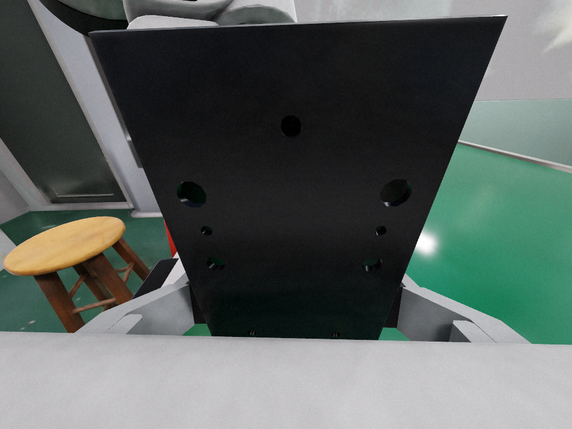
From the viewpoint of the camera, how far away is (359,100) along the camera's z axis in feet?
0.11

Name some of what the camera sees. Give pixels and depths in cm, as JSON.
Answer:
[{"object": "wooden stool", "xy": [91, 241], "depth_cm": 65.9}]

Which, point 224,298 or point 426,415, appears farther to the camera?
point 224,298

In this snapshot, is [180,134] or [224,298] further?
[224,298]

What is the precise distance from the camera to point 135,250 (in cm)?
151.6

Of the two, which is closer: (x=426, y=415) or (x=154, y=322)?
(x=426, y=415)

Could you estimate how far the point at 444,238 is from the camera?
16.66 inches

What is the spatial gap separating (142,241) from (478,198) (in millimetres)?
2049

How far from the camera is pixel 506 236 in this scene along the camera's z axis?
425mm

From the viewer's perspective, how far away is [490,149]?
101.8 centimetres

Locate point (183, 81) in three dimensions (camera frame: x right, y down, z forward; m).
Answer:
(-0.017, -0.022, 0.033)

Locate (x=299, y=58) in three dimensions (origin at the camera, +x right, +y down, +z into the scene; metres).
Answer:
(0.002, -0.024, 0.030)

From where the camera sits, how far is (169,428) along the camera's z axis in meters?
0.03

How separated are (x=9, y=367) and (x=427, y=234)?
0.55 m

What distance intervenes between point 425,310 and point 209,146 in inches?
3.12

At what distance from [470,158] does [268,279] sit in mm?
1272

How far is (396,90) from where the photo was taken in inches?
1.26

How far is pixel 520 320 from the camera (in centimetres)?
27.0
